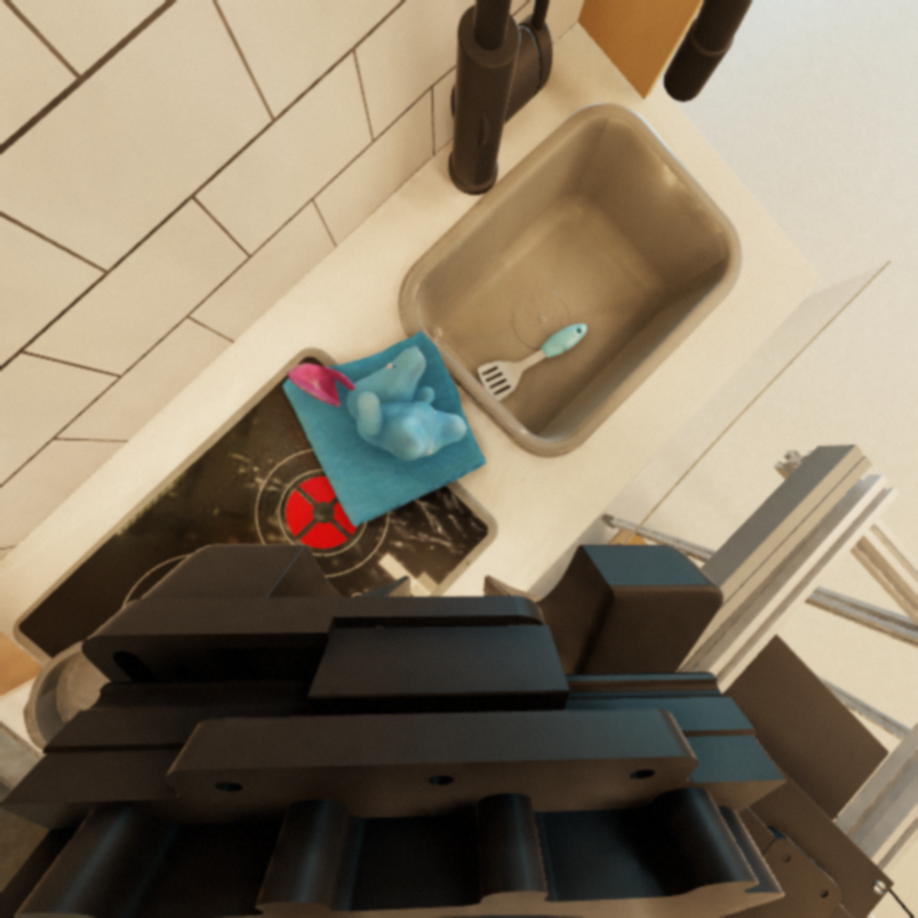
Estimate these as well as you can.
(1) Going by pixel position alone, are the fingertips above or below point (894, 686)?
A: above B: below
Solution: A
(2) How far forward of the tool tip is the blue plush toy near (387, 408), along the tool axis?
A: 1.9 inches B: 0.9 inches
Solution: A
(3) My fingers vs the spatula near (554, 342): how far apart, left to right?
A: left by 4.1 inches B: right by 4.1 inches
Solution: B
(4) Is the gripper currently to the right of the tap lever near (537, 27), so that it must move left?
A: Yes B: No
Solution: B
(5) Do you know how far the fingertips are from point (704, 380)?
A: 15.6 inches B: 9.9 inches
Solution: B
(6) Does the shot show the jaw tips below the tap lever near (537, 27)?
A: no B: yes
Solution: B
